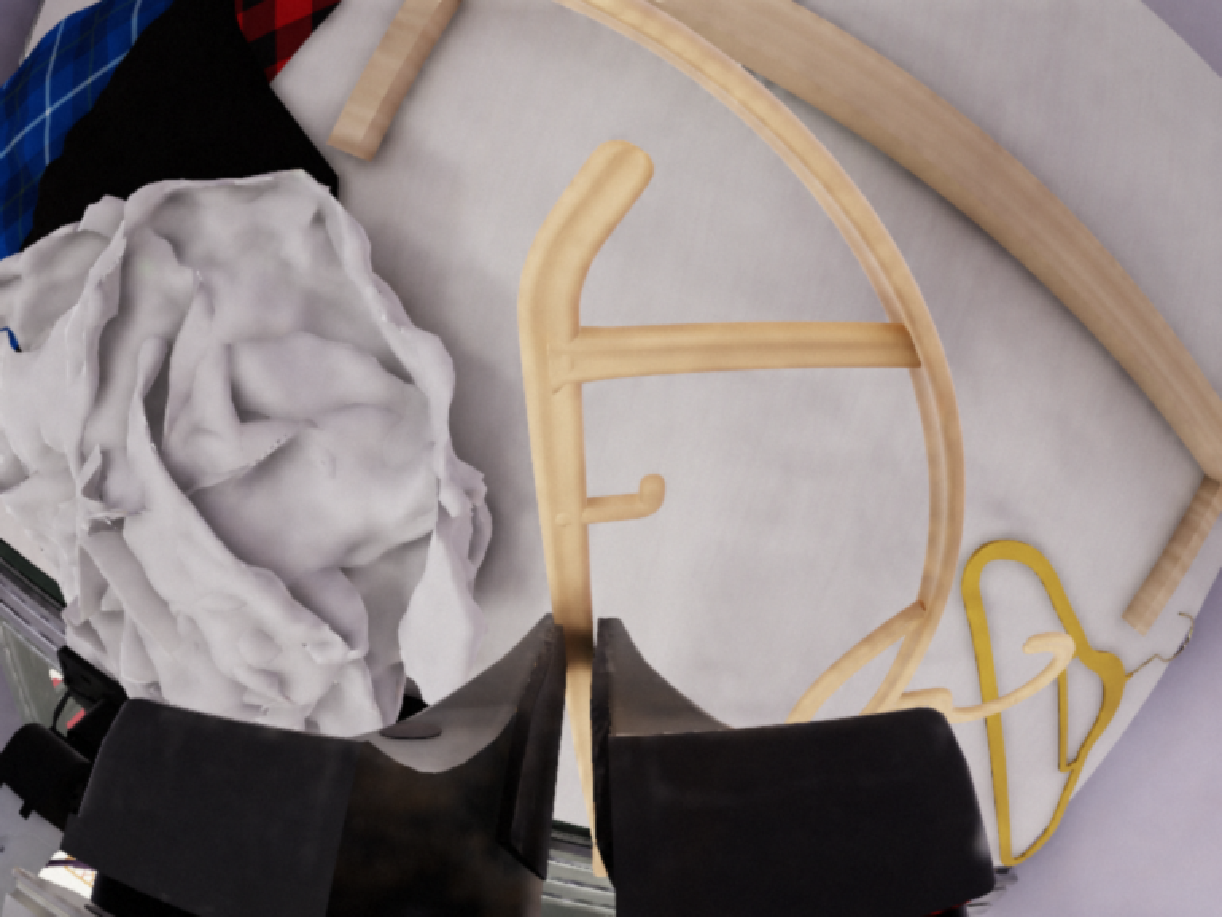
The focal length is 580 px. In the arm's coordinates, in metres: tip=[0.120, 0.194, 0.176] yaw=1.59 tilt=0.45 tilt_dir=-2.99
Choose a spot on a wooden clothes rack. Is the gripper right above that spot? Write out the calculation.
Wooden clothes rack: pixel (1125, 331)
Spot straight below the gripper: (614, 439)
Gap right in the image ≈ 0.286 m
Gap up in the image ≈ 0.074 m
Image right, in the arm's axes = (cos(yaw), sin(yaw)) = (cos(1.59), sin(1.59)) = (-0.019, 1.000)
Image up, in the arm's axes = (-sin(yaw), cos(yaw)) = (-1.000, -0.019)
Move = gap right × image right + gap up × image up = 0.286 × (-0.019, 1.000) + 0.074 × (-1.000, -0.019) = (-0.079, 0.285) m
Goal = tip + move = (0.120, 0.194) + (-0.079, 0.285) = (0.041, 0.479) m
Length of the move = √((-0.079)² + 0.285²) = 0.296 m
Lined up (within 0.02 m)? 0.296 ≥ 0.02, so no
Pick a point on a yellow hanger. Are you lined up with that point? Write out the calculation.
Yellow hanger: pixel (1087, 656)
Spot straight below the gripper: (614, 439)
Gap right in the image ≈ 0.350 m
Gap up in the image ≈ -0.158 m
Image right, in the arm's axes = (cos(yaw), sin(yaw)) = (cos(1.59), sin(1.59)) = (-0.019, 1.000)
Image up, in the arm's axes = (-sin(yaw), cos(yaw)) = (-1.000, -0.019)
Move = gap right × image right + gap up × image up = 0.350 × (-0.019, 1.000) + (-0.158) × (-1.000, -0.019) = (0.151, 0.353) m
Goal = tip + move = (0.120, 0.194) + (0.151, 0.353) = (0.271, 0.547) m
Length of the move = √(0.151² + 0.353²) = 0.384 m
Lined up (within 0.02 m)? 0.384 ≥ 0.02, so no
